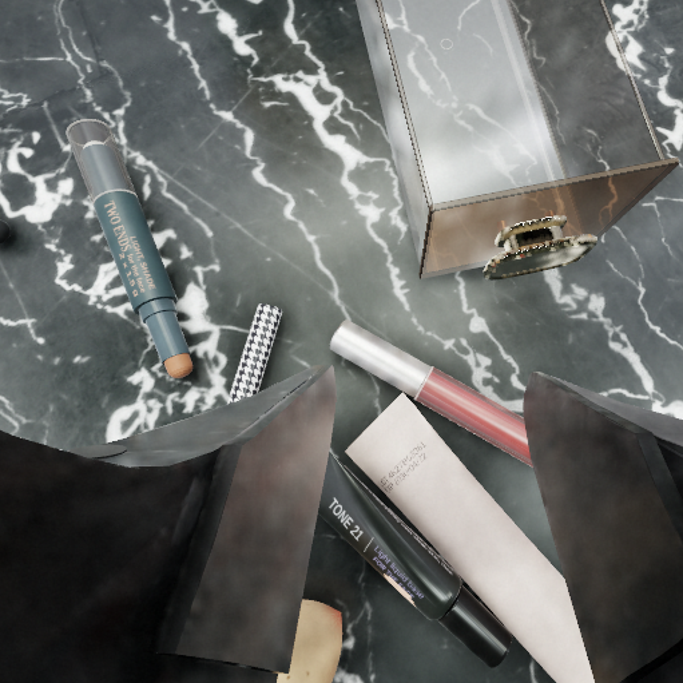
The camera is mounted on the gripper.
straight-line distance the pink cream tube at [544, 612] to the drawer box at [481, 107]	8 inches
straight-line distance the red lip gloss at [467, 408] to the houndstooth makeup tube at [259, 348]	3 inches
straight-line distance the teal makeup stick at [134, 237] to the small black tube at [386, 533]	6 inches
